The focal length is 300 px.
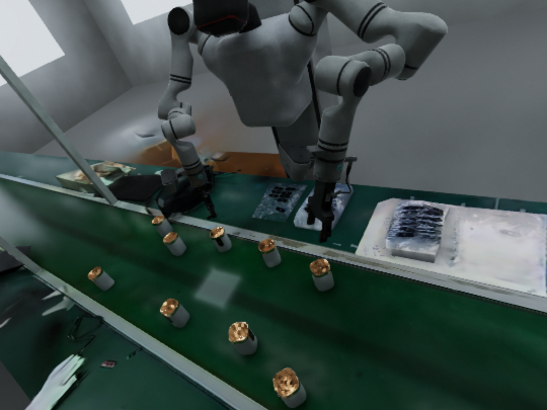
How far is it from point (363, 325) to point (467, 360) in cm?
20.3

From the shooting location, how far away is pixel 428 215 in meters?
0.838

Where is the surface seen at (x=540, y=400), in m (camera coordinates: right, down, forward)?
(0.458, 0.340, 0.521)

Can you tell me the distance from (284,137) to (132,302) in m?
0.816

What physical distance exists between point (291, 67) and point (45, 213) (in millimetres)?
1655

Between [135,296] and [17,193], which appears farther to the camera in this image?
[17,193]

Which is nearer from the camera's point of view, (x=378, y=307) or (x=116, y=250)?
(x=378, y=307)

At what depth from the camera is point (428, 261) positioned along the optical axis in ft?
2.515

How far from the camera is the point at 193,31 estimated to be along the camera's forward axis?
933mm

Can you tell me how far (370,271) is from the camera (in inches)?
31.52

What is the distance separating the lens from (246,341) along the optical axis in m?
0.672

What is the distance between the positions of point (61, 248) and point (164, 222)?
606 millimetres

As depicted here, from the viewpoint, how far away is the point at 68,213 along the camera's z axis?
1.569 meters

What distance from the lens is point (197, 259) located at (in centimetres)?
101.7

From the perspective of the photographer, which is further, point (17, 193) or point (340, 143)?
point (17, 193)

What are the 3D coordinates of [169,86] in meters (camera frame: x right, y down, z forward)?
(-0.341, -0.378, 0.979)

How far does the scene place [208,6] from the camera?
0.747 meters
